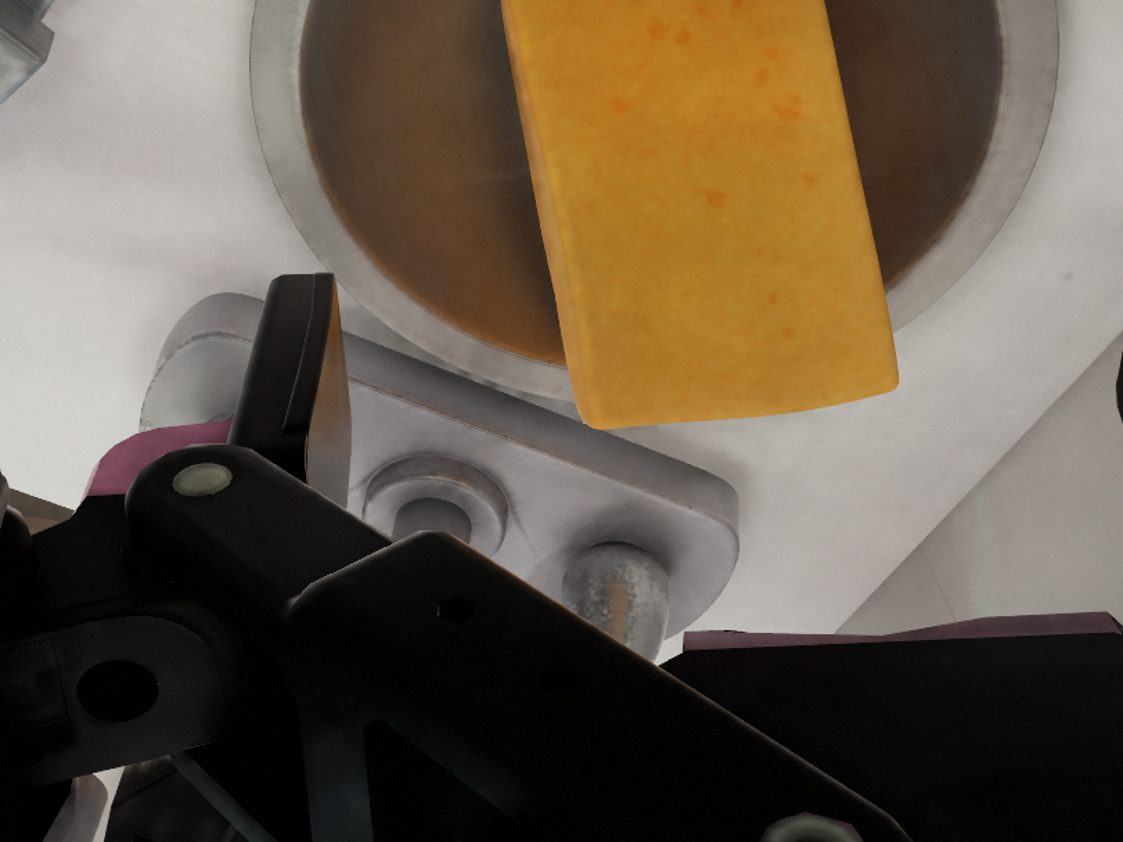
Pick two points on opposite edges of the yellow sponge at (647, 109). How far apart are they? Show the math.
Real size ≈ 5.5 cm
Endpoints: (523, 134), (838, 73)
Size in pixels = √((838 − 523)² + (134 − 73)²) = 321 px
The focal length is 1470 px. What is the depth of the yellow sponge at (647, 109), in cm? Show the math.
Depth = focal length × real size ÷ size in pixels = 1470 × 5.5 ÷ 321 = 25.2 cm
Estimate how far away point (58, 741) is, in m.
0.111
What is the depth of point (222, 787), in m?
0.115
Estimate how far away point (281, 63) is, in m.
0.306
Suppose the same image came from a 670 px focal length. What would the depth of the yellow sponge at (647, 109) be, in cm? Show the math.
Depth = focal length × real size ÷ size in pixels = 670 × 5.5 ÷ 321 = 11.5 cm
